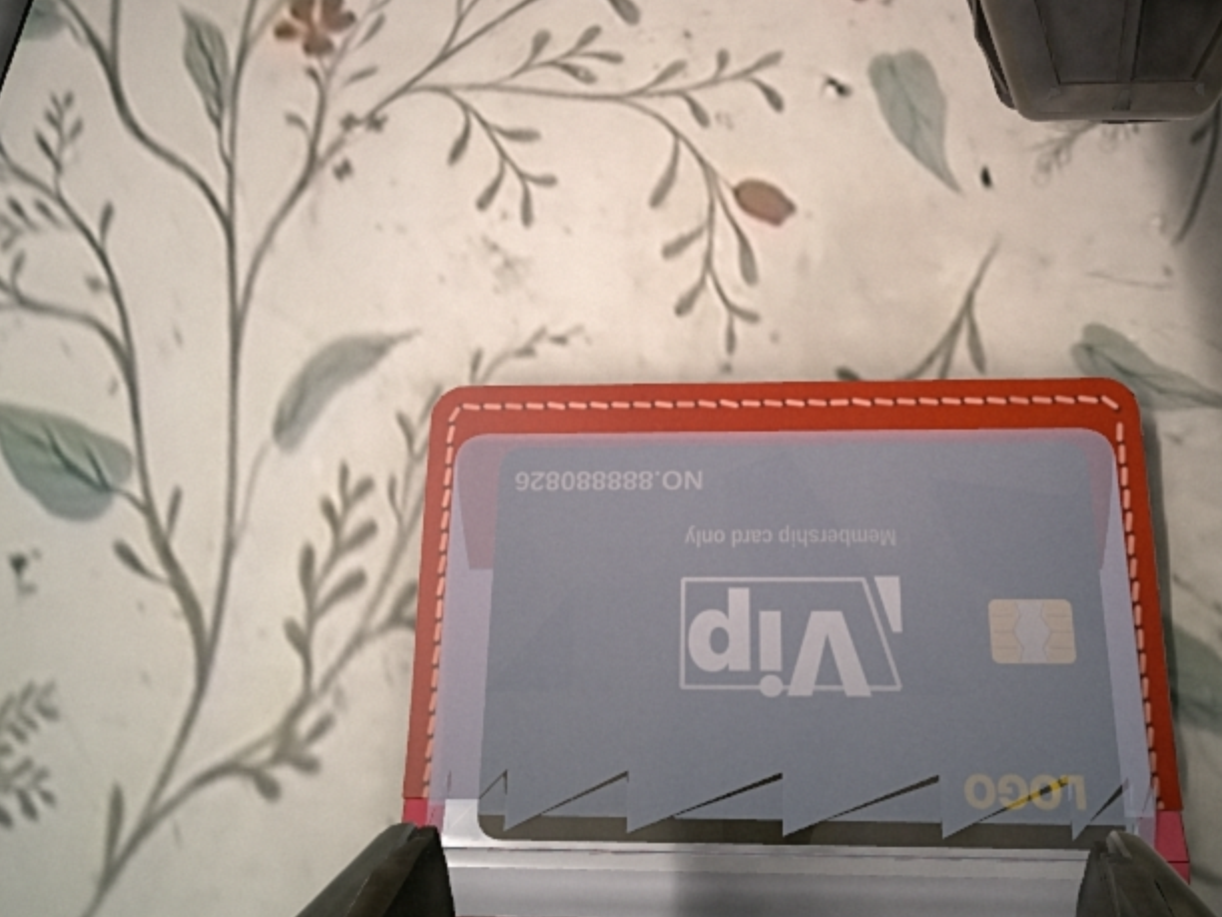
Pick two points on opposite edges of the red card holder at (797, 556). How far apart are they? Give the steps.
Physical span ≈ 10.5 cm
Opposite edges: (413, 662), (1166, 662)
Apparent span = 1166 - 413 = 753 px
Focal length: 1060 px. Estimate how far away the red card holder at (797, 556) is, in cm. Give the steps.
Distance = focal length · physical span / apparent span = 1060 · 10.5 / 753 = 14.8 cm
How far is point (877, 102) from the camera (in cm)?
19.1
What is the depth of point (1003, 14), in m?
0.079
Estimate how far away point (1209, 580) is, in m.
0.154
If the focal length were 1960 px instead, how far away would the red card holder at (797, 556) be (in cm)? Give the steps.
Distance = focal length · physical span / apparent span = 1960 · 10.5 / 753 = 27.3 cm
